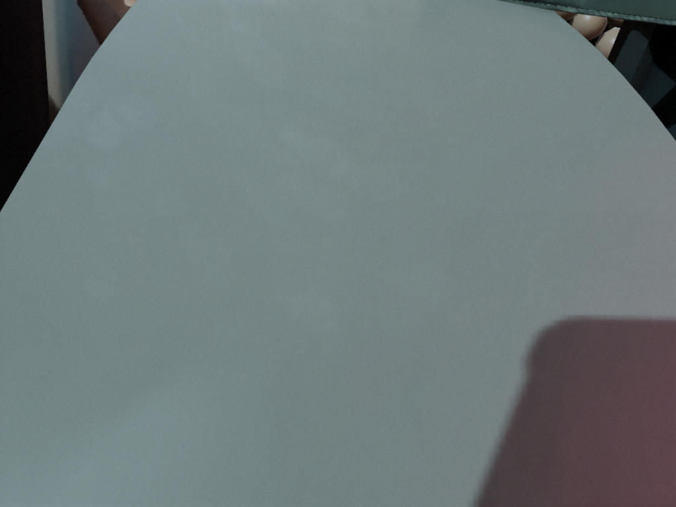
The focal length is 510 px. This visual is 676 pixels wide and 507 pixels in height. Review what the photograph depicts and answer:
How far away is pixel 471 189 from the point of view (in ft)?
0.224

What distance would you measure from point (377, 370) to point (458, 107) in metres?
0.054

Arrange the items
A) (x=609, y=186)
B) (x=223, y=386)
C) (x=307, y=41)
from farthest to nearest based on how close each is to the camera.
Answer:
(x=307, y=41) > (x=609, y=186) > (x=223, y=386)

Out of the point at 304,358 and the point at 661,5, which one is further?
the point at 661,5

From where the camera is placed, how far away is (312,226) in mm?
61

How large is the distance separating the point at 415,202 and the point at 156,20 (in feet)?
0.239

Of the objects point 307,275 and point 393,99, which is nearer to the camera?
point 307,275

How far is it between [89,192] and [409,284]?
0.131 ft

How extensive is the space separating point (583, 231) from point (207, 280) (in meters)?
0.045

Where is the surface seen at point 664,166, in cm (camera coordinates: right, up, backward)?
(4.8, 1.3, -7.6)

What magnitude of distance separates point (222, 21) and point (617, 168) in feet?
0.262

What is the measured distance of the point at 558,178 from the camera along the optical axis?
7.2 cm

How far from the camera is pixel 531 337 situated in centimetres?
5.1

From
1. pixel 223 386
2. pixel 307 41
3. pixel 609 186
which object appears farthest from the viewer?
pixel 307 41

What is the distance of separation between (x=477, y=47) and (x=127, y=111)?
6.9 cm

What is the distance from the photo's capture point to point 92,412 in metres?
0.042

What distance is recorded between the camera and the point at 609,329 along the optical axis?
5.2cm

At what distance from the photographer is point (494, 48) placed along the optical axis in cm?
10.5

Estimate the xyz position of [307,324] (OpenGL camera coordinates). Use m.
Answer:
(-0.003, -0.007, -0.050)

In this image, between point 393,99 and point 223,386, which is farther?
point 393,99

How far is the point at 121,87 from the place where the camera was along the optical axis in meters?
0.082

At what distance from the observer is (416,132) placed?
0.078 metres

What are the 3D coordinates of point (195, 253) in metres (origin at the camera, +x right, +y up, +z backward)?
(-0.015, 0.000, -0.056)
